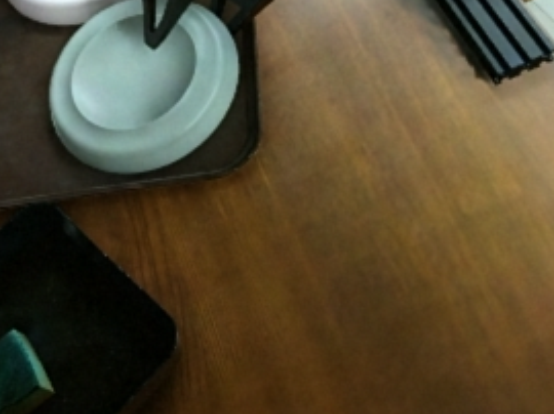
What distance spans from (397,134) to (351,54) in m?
0.10

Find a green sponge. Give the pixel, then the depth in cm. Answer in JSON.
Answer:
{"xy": [15, 380], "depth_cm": 57.1}

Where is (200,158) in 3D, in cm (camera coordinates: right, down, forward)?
(-6.7, -4.4, 65.5)

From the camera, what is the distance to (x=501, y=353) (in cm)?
54.7

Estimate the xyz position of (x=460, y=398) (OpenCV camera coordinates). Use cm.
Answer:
(13.4, 13.7, 53.9)

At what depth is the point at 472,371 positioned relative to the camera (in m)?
0.55

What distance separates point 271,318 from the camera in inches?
23.13

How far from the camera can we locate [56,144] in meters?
0.69

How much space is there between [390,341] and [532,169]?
18.8 cm

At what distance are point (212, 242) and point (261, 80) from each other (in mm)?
165

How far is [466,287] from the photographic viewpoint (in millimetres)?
571

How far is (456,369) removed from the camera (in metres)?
0.55

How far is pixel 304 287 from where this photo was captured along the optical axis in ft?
1.95

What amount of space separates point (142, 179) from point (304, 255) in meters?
0.16

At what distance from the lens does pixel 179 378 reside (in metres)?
0.58

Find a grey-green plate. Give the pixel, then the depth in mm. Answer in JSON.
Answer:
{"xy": [128, 132], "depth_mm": 645}
